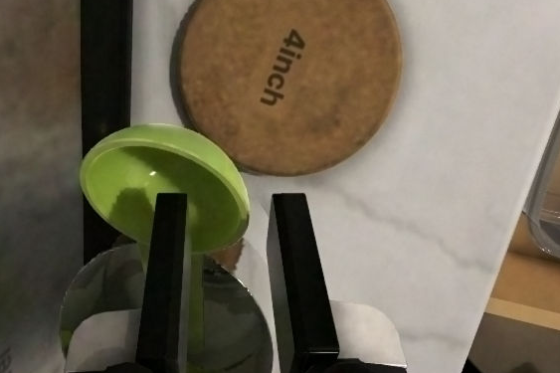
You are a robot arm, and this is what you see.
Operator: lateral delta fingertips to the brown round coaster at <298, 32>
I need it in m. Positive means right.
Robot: 0.032
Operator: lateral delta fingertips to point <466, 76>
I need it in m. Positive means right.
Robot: 0.105
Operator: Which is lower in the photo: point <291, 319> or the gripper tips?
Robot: point <291, 319>
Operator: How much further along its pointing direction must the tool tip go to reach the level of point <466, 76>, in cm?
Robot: 10.1
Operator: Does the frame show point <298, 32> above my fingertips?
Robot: yes
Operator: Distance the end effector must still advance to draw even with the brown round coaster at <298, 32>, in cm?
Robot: 11.2
